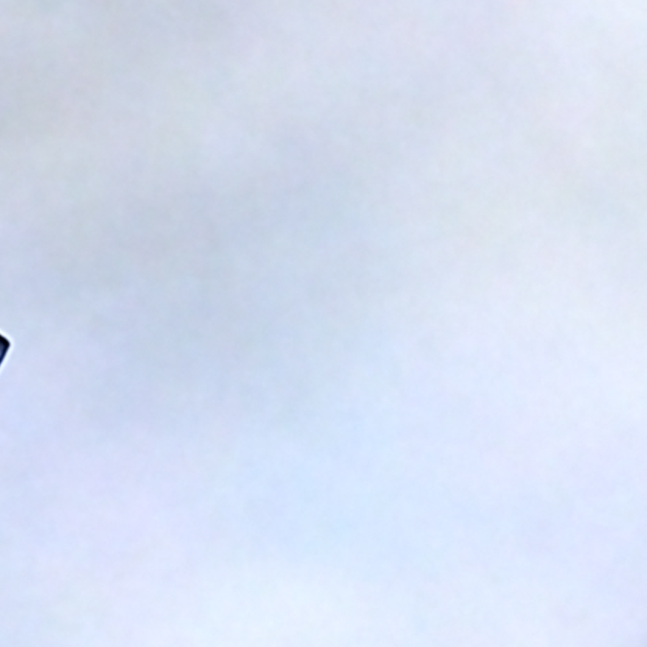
i need the depth for the point at (133, 78)
A rough figure will do. Answer in a sentence.
The distance from the camera to the point at (133, 78) comes out to 0.62 meters.
I want to know how far the point at (491, 454) is from the camera. A rough figure will do. Answer in a sentence.
The depth of the point at (491, 454) is 0.59 meters.
the depth at the point at (127, 248)? A rough figure will do. Answer in a sentence.
The distance from the camera to the point at (127, 248) is 0.60 meters.
